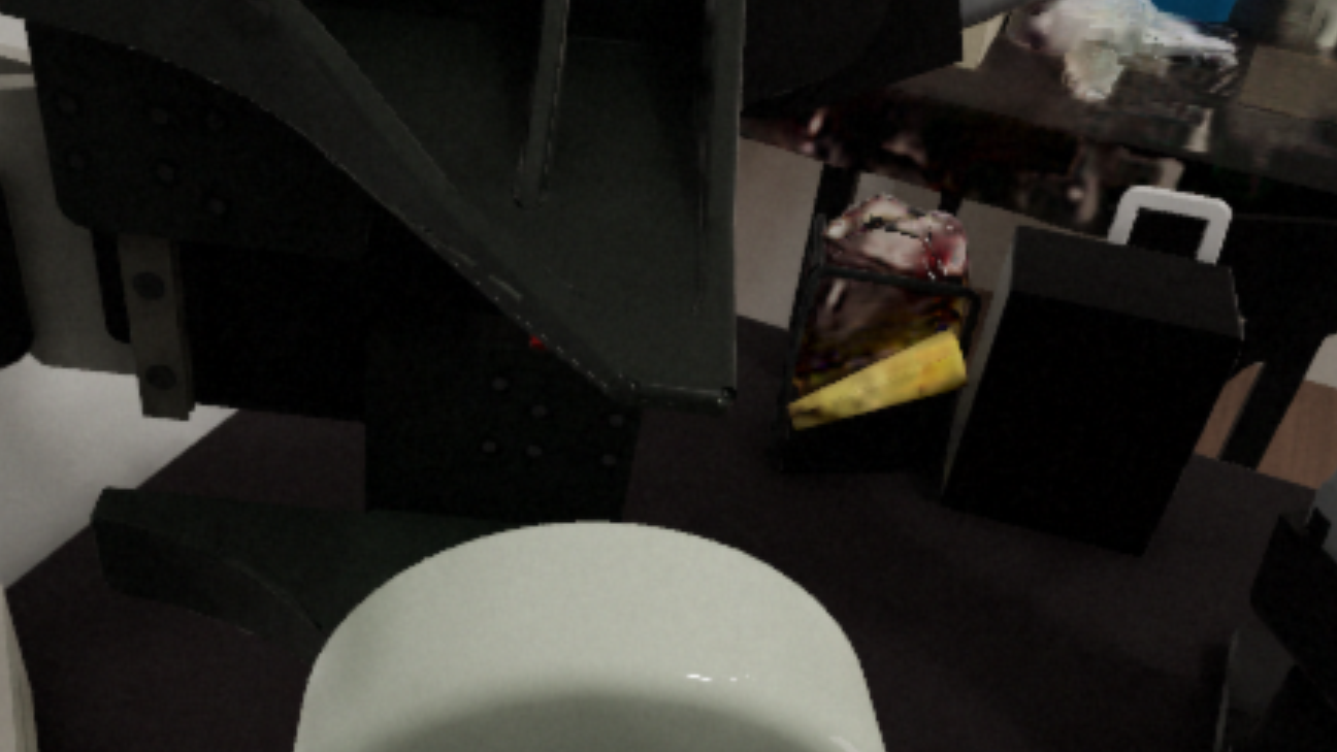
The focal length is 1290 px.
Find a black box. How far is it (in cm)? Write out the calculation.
Position in the image: (1121, 329)
Edges: (1048, 534), (1160, 188)
Apparent size = sqrt((1160 - 1048)^2 + (534 - 188)^2) = 364 px
Actual size: about 18.9 cm
Distance = focal length * actual size / apparent size = 1290 * 18.9 / 364 = 67.0 cm
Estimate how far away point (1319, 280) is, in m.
1.11
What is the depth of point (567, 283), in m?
0.14
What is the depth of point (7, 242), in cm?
23.1
